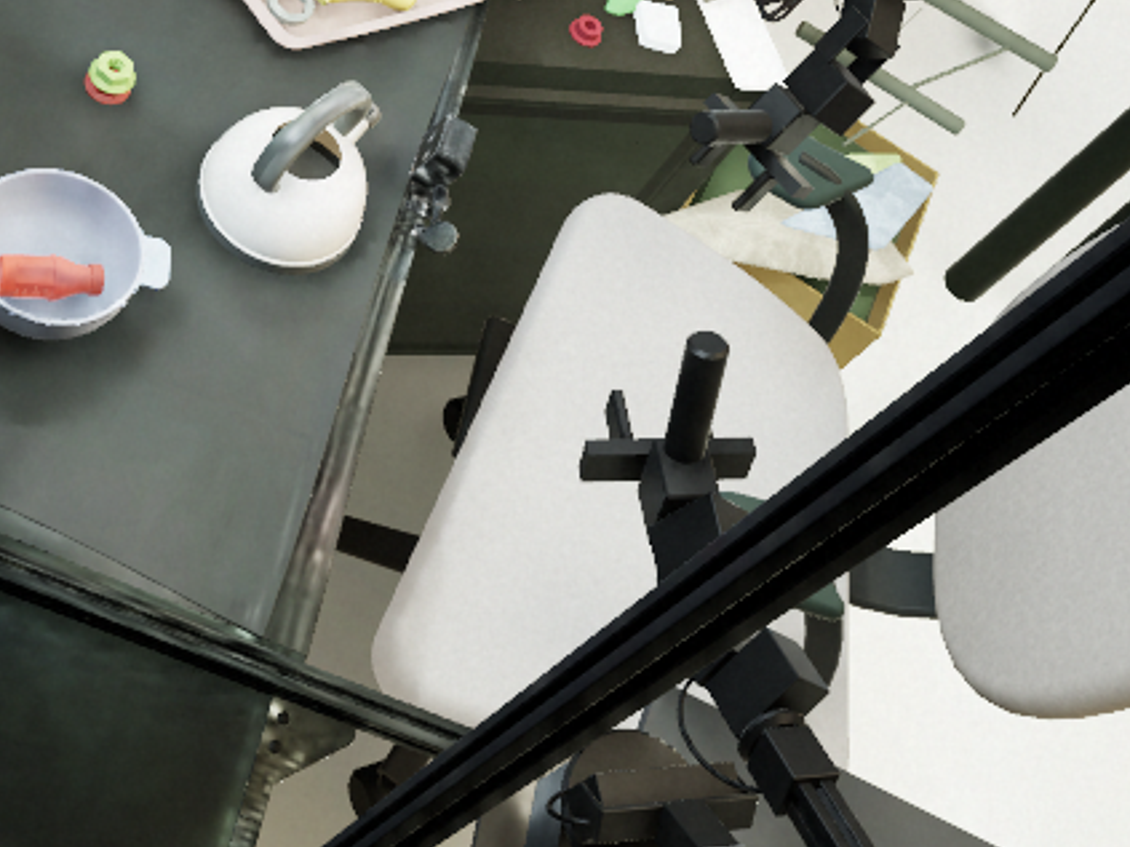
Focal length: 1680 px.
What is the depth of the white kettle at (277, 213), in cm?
119.7
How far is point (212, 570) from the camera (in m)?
1.07
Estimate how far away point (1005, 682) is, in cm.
137.3
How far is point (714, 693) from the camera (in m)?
0.87
